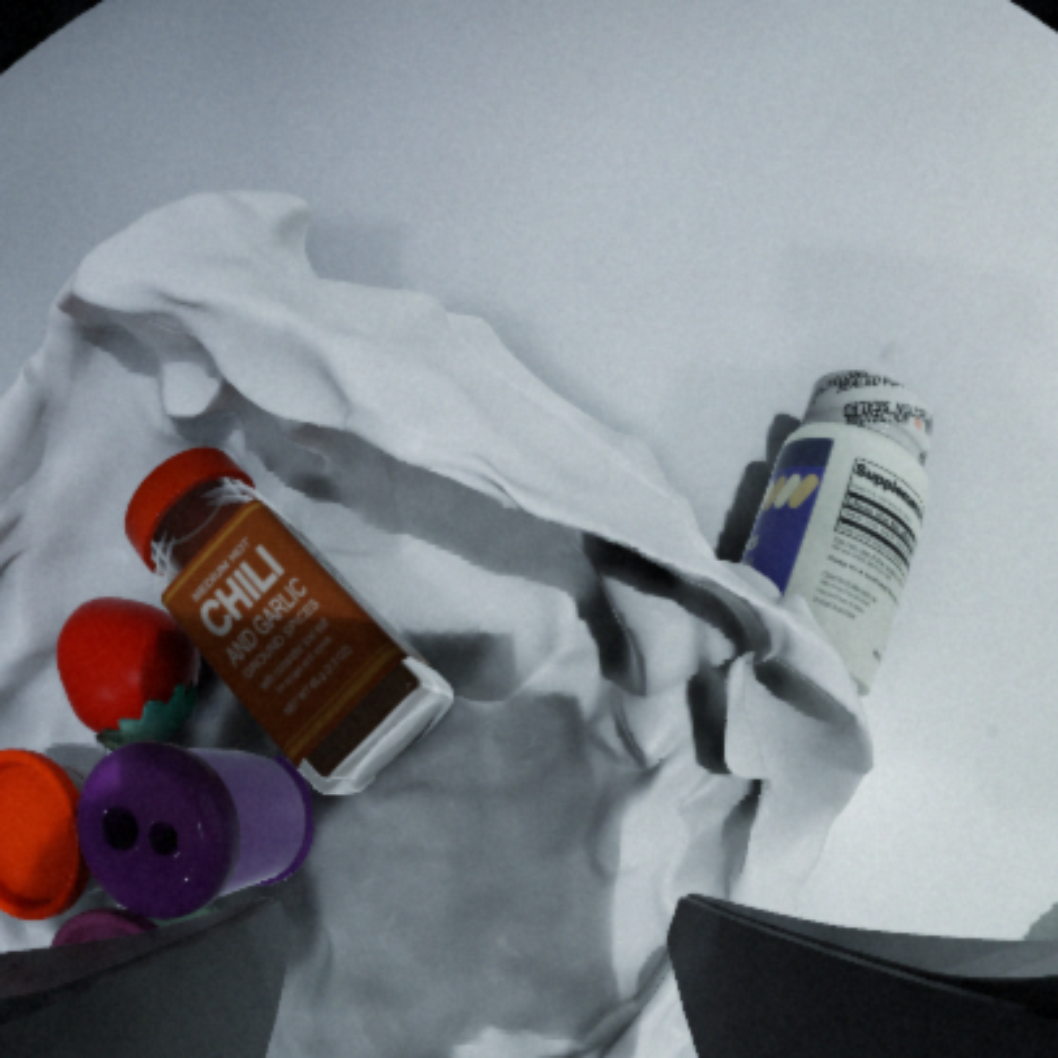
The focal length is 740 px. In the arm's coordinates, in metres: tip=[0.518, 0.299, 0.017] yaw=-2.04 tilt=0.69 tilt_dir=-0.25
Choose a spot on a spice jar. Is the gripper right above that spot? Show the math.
Spice jar: at (379, 704)
Spot straight below the gripper: (535, 840)
Error right in the picture ≈ -0.036 m
Error up in the picture ≈ 0.038 m
Picture right, in the arm's axes = (cos(yaw), sin(yaw)) = (cos(-2.04), sin(-2.04)) = (-0.452, -0.892)
Picture up, in the arm's axes = (-sin(yaw), cos(yaw)) = (0.892, -0.452)
Move = error right * picture right + error up * picture up = -0.036 * (-0.452, -0.892) + 0.038 * (0.892, -0.452) = (0.050, 0.015) m
Target = tip + move = (0.518, 0.299) + (0.050, 0.015) = (0.568, 0.314) m
Length of the move = sqrt(0.050^2 + 0.015^2) = 0.052 m
Lined up (within 0.02 m)? 0.052 >= 0.02, so no
